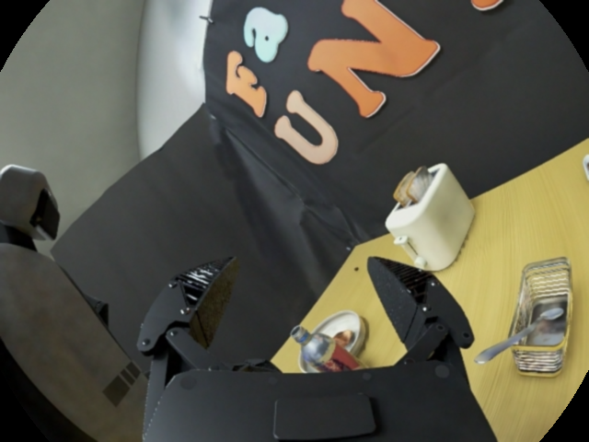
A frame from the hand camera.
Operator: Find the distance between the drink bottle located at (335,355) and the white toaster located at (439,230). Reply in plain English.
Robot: Roughly 33.2 cm.
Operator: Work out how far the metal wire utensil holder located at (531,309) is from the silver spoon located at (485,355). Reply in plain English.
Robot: Looks like 17.4 cm.
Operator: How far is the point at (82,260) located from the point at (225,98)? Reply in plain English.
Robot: approx 139.0 cm
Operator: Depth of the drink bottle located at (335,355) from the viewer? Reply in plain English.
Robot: Estimated at 34.1 cm.
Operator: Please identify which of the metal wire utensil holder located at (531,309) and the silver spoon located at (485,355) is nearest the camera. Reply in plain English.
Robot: The closer one is the silver spoon.
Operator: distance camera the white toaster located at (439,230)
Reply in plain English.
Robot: It's roughly 42.2 cm from the lens.
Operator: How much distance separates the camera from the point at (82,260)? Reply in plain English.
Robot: Close to 101.7 cm.
